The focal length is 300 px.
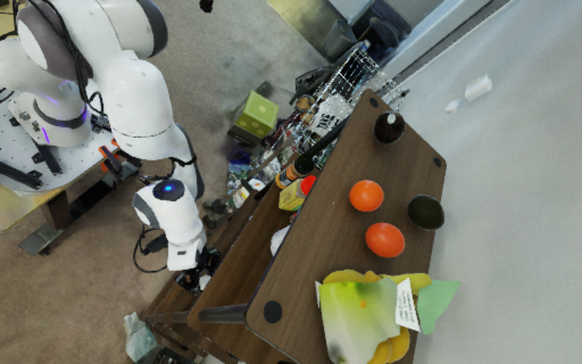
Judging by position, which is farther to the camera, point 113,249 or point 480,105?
point 113,249

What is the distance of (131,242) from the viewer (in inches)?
62.99

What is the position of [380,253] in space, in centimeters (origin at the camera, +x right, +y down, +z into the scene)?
(15.2, 12.1, 50.8)

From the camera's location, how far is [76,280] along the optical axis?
56.19 inches

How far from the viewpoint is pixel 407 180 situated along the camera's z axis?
66.7cm

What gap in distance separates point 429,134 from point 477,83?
0.808 feet

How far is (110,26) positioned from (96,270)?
4.599ft

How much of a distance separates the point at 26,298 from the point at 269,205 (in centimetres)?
127.2

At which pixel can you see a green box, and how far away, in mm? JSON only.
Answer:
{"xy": [254, 131], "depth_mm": 2059}

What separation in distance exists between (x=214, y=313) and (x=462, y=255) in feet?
1.867

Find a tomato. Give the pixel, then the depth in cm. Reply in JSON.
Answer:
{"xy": [382, 239], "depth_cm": 49.6}

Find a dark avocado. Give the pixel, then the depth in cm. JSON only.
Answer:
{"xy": [393, 124], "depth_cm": 61.2}

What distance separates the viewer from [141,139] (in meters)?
0.538

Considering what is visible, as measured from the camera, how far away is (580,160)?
625 millimetres

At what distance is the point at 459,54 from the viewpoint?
1.553 metres

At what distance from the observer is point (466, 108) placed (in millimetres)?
1136

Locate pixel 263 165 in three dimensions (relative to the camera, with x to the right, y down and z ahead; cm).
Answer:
(-12.4, -7.3, 132.3)

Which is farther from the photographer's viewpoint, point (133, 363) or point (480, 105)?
point (133, 363)

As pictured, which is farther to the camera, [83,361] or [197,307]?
[83,361]

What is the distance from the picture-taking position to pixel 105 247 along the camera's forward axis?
5.024ft
